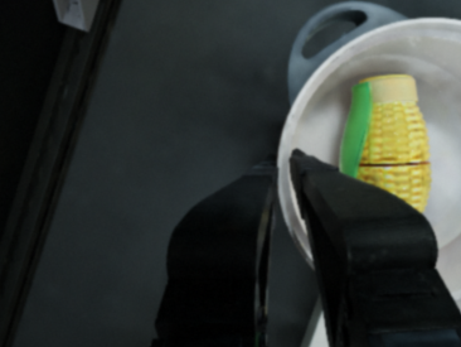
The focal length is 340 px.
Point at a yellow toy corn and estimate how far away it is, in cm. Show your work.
Location: (404, 120)
Edges: (394, 74), (395, 165)
Size in the image = sqrt((395 - 394)^2 + (165 - 74)^2) = 91 px
Actual size: about 4.1 cm
Distance from the camera = focal length * actual size / size in the image = 340 * 4.1 / 91 = 15.3 cm
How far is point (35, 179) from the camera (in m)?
0.24
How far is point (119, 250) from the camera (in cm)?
25.6
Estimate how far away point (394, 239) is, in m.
0.07
